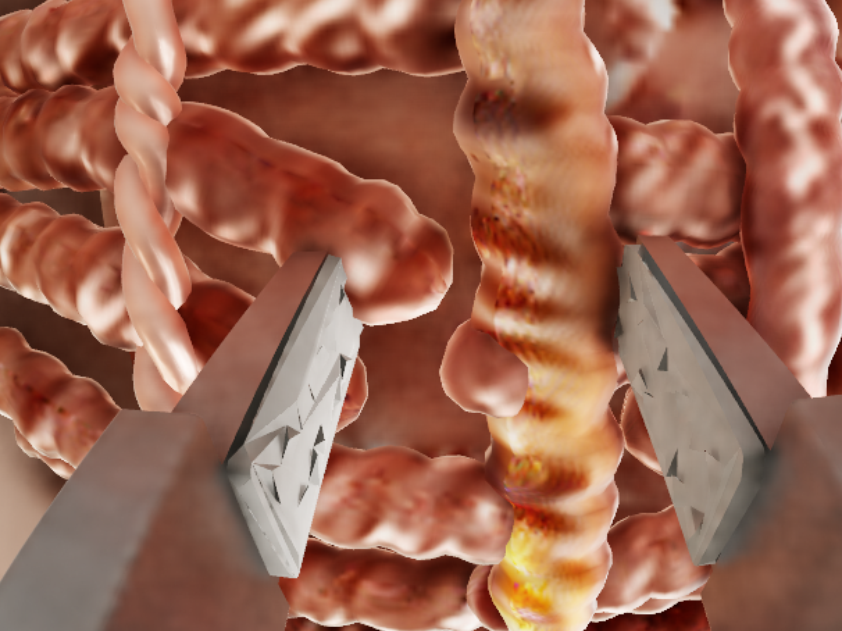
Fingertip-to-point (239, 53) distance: five centimetres.
